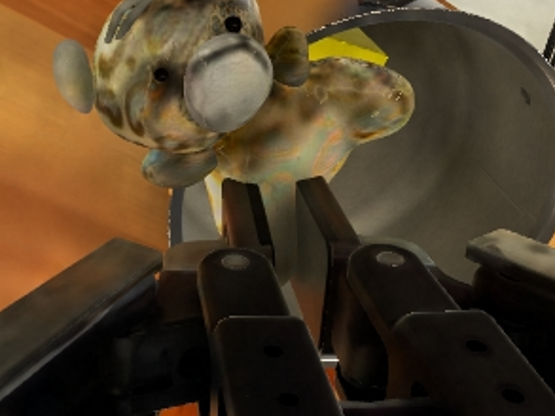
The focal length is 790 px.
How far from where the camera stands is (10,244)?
29.3cm

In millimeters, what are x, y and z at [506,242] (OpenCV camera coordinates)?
(34, 5, 127)

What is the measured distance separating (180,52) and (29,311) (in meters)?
0.059

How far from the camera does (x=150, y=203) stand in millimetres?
300

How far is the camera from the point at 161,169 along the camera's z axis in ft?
0.502

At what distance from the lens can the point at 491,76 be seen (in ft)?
0.924

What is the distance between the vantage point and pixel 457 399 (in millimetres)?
93

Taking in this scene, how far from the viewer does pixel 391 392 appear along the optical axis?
0.112m

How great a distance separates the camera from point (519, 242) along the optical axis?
5.02 inches

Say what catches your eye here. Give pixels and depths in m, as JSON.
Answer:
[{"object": "toy", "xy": [192, 80], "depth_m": 0.135}]

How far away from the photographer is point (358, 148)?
309mm

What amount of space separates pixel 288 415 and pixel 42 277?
23.8 cm

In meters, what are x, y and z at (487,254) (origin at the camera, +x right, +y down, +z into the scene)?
(0.031, 0.007, 0.125)
